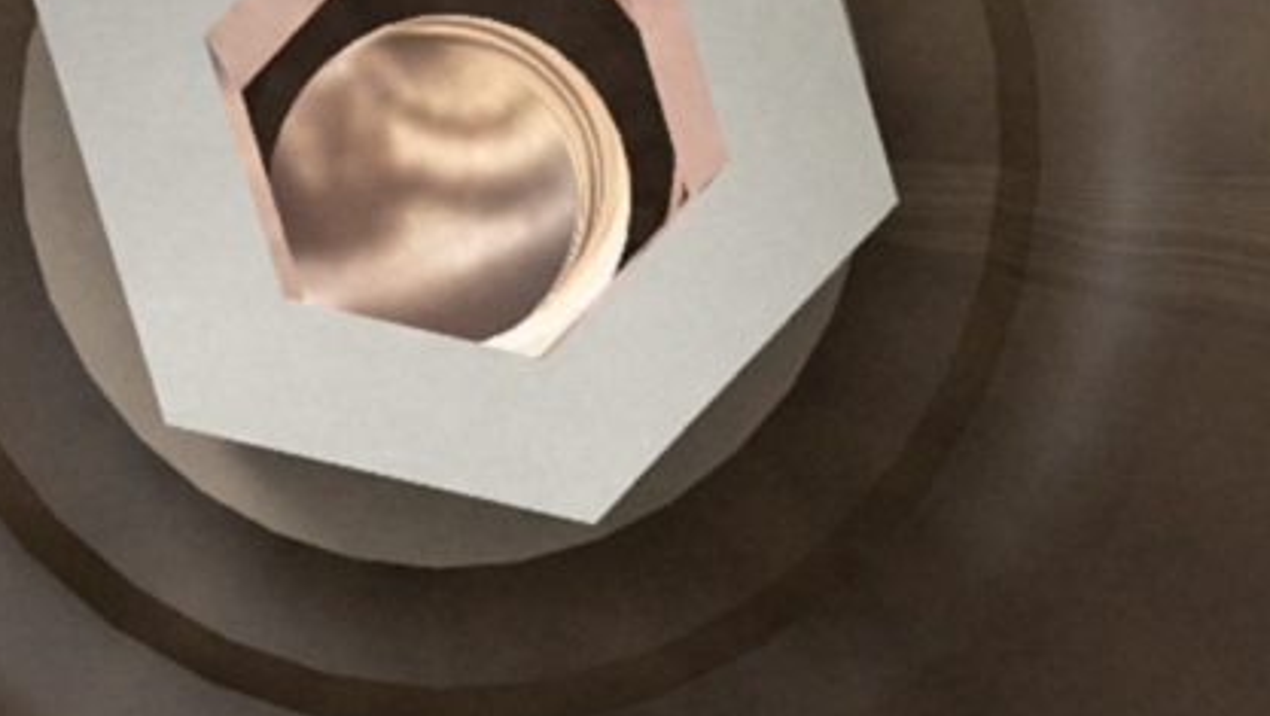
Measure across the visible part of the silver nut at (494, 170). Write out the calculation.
True size: about 2.3 cm
Edge pixels: (89, 170), (888, 170)
Apparent size = 888 - 89 = 799 px
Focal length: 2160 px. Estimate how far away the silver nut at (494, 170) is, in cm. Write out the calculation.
Depth = focal length * true size / apparent size = 2160 * 2.3 / 799 = 6.2 cm
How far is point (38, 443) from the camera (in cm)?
7.5
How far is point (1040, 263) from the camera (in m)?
0.077
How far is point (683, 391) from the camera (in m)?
0.061
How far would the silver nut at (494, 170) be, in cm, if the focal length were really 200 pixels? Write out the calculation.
Depth = focal length * true size / apparent size = 200 * 2.3 / 799 = 0.6 cm
